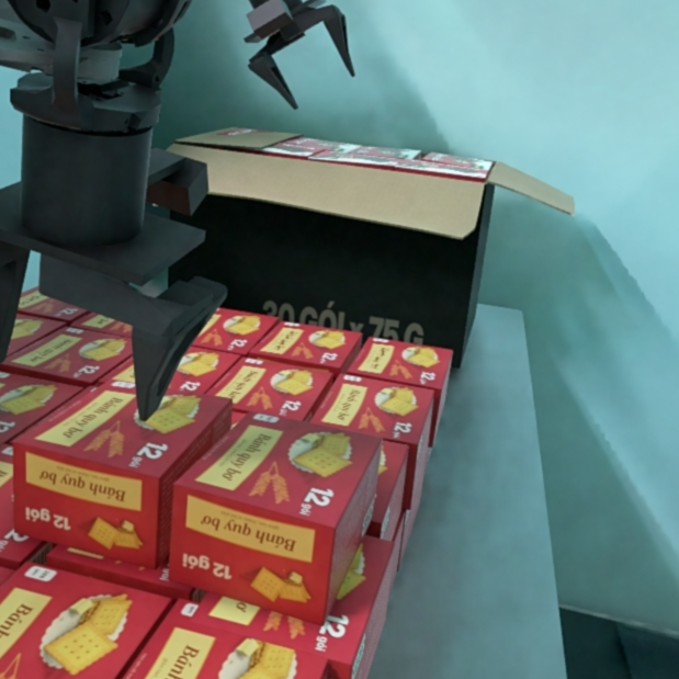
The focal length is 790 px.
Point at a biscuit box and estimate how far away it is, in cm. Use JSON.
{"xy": [236, 508], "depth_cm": 41.9}
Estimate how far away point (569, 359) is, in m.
1.39
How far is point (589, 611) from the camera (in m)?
1.50
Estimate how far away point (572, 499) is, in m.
1.46
